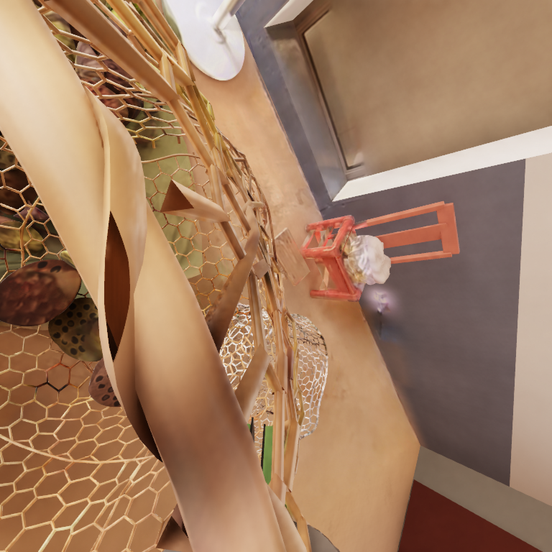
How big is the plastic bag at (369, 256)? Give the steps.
True size: about 26.2 cm
Edge pixels: (369, 235), (369, 284)
Apparent size = 284 - 235 = 49 px
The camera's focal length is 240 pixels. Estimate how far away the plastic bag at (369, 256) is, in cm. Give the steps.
Distance = focal length * true size / apparent size = 240 * 26.2 / 49 = 128.3 cm
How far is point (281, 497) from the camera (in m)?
0.05
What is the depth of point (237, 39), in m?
1.04
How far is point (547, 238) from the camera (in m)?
1.03
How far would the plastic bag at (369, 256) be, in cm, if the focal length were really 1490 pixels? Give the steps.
Distance = focal length * true size / apparent size = 1490 * 26.2 / 49 = 796.7 cm
